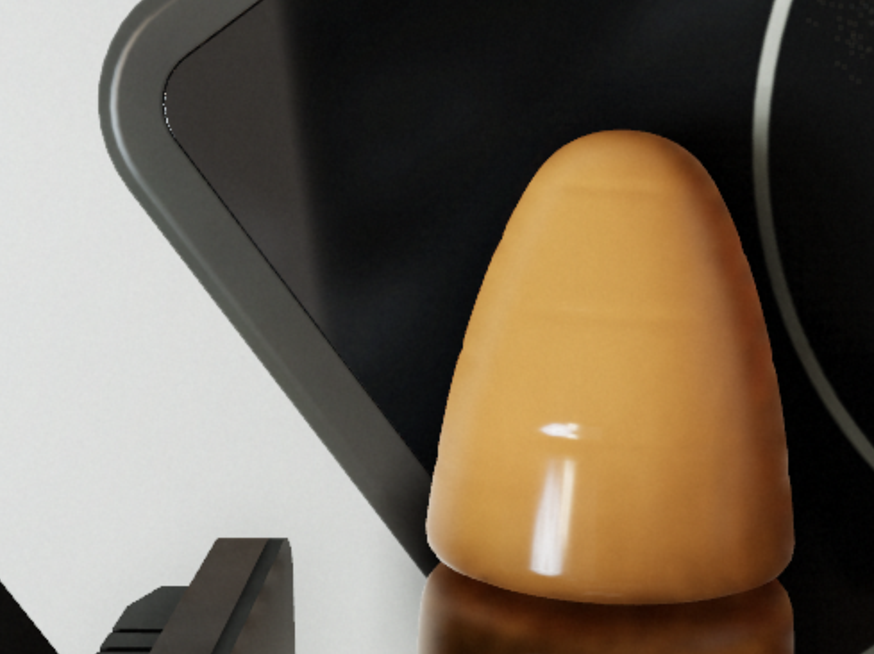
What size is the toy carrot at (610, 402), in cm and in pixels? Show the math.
Real span ~ 4.4 cm
Edge pixels: (610, 130), (610, 603)
Apparent span = 603 - 130 = 473 px
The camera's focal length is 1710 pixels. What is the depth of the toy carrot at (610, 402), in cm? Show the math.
Distance = focal length * real span / apparent span = 1710 * 4.4 / 473 = 15.9 cm
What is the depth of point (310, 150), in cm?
18.5
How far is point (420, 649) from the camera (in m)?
0.167
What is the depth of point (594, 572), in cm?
15.3
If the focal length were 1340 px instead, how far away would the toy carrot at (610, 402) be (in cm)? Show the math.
Distance = focal length * real span / apparent span = 1340 * 4.4 / 473 = 12.5 cm
